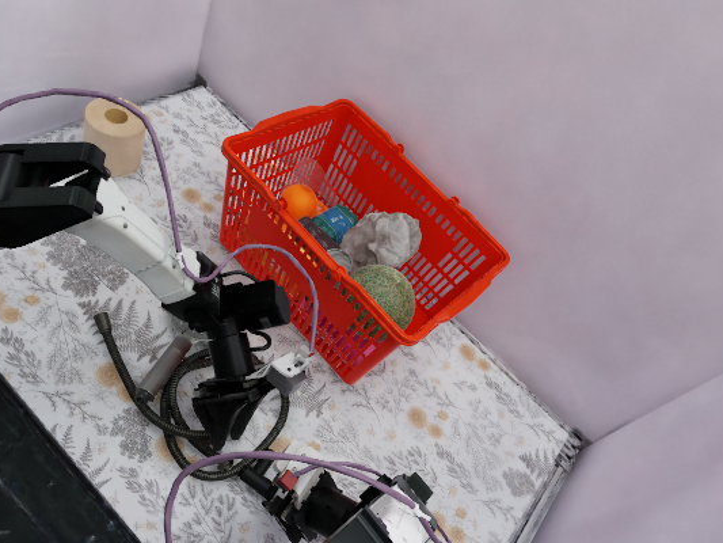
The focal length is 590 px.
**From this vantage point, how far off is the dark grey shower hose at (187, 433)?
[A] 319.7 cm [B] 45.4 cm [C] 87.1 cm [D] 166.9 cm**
C

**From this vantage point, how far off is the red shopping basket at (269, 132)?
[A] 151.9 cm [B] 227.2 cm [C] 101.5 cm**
C

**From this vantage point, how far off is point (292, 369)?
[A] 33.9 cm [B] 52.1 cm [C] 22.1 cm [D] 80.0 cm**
D

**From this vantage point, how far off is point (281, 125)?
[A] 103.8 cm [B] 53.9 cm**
A

